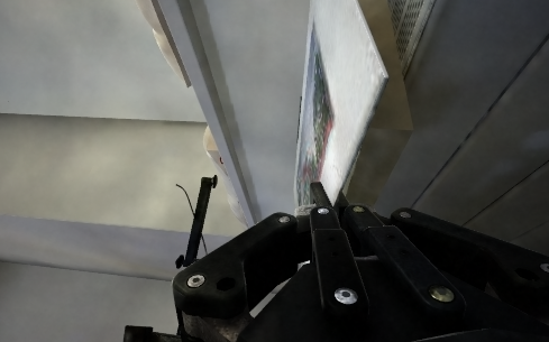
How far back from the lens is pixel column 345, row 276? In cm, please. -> 8.2
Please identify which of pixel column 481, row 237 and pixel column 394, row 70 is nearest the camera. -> pixel column 481, row 237
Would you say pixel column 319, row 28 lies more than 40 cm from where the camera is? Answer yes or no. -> No.
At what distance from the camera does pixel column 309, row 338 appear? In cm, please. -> 7.0
